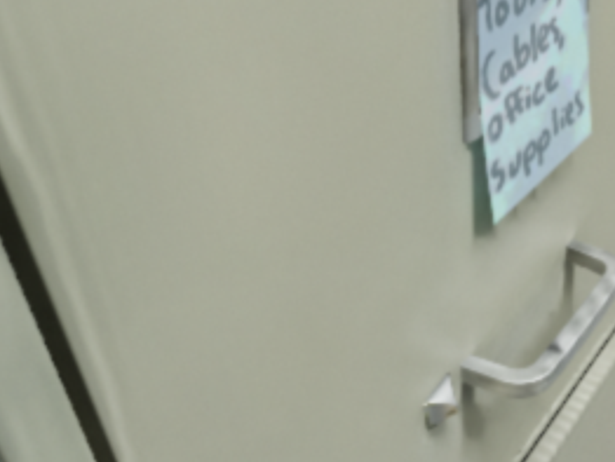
What is the depth value of the spot at pixel (604, 395)?
a) 19.9cm
b) 42.8cm
Answer: b) 42.8cm
Would the paper note located at (538, 94) be more than 50cm from the camera in this shot?
a) No
b) Yes
Answer: a) No
Answer this for the image: the spot at pixel (193, 460) closer to the camera than the spot at pixel (318, 383)?
a) No
b) Yes
Answer: b) Yes
Tell me the distance between the paper note located at (538, 94) and the spot at pixel (153, 284).
a) 27.6cm
b) 8.8cm
c) 15.6cm
Answer: c) 15.6cm
How far away does the spot at pixel (526, 15) sit from the point where this was shot?
a) 6.7cm
b) 12.9cm
c) 47.9cm
d) 24.9cm
Answer: d) 24.9cm
How far do you reckon the spot at pixel (26, 235) is from the spot at pixel (318, 383)?
a) 10.0cm
b) 6.4cm
c) 24.6cm
d) 15.7cm
Answer: a) 10.0cm
Estimate how far from the lens the spot at pixel (153, 284) is.
a) 12.1cm
b) 23.8cm
c) 17.0cm
d) 33.3cm
Answer: c) 17.0cm
Tell me the distance between the spot at pixel (604, 395) and the spot at pixel (193, 460).
a) 30.3cm
b) 42.5cm
Answer: a) 30.3cm
